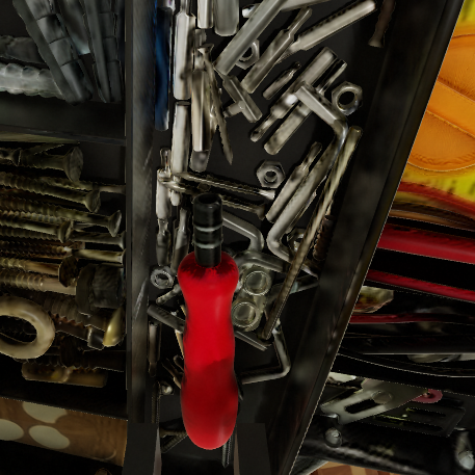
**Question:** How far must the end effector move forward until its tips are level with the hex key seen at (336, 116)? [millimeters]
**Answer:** 34 mm

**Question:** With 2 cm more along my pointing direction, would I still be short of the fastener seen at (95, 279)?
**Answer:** yes

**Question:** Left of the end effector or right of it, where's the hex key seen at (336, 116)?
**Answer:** right

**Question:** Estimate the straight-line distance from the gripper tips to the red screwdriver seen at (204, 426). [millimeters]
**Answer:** 32 mm

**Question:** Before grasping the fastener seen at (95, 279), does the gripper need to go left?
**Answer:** yes

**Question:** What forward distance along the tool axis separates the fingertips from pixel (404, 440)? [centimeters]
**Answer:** 5.8 cm

